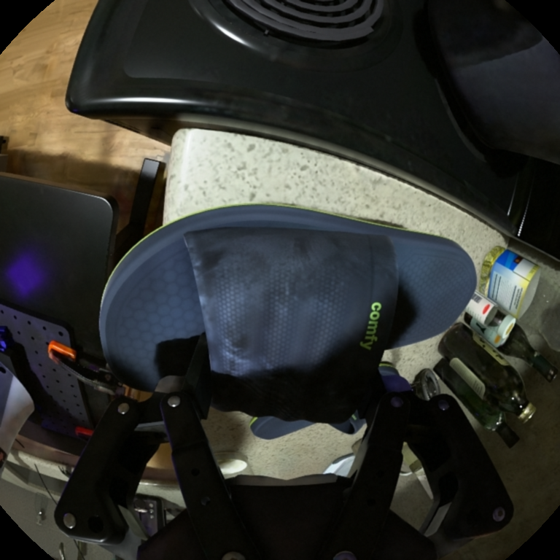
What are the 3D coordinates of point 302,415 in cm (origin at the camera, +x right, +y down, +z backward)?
(1.0, 6.3, -10.3)

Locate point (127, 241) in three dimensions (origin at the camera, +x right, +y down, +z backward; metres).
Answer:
(-0.514, -0.129, -0.722)

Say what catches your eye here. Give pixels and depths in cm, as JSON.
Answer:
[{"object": "olive oil bottle", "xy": [510, 390], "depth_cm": 25.5}, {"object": "navy slipper", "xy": [263, 281], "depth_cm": 9.1}, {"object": "small jar", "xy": [491, 313], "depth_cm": 30.6}]

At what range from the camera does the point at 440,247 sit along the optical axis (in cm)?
14.0

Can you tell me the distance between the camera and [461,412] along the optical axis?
0.064 m

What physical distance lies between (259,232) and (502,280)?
45.2 centimetres

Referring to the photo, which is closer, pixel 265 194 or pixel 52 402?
pixel 265 194

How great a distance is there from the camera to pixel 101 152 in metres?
0.759

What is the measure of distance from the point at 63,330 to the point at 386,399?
316 millimetres

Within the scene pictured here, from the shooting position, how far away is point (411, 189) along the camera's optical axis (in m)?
0.250

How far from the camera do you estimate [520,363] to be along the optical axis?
1.028ft

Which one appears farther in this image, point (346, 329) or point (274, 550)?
point (346, 329)

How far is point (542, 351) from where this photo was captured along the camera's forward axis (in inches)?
10.66

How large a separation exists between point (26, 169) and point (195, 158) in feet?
4.177

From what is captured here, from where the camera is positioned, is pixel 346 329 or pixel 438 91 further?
pixel 438 91

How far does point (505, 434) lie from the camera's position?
266mm

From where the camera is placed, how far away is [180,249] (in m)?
0.102

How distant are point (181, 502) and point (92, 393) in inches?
24.88
